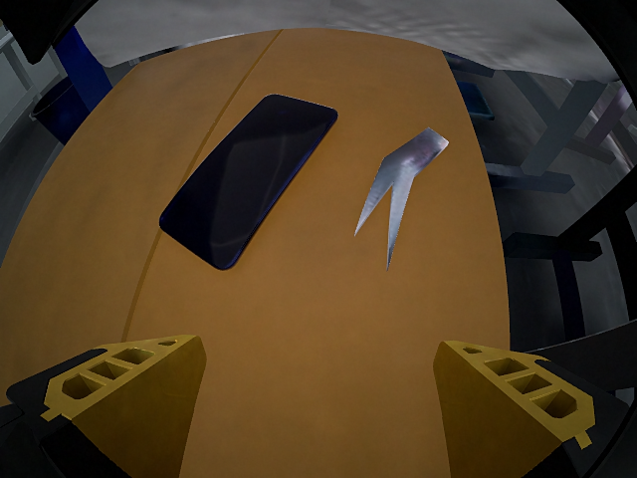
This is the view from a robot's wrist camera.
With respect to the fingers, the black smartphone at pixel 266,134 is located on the left.
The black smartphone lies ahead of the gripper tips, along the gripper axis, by 16.4 cm.
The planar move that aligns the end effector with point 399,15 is 8.5 cm right and 22.1 cm up.
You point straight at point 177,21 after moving 17.1 cm left and 22.2 cm up.
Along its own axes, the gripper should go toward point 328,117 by 0.3 cm right and 8.5 cm up.
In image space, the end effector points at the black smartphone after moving up.
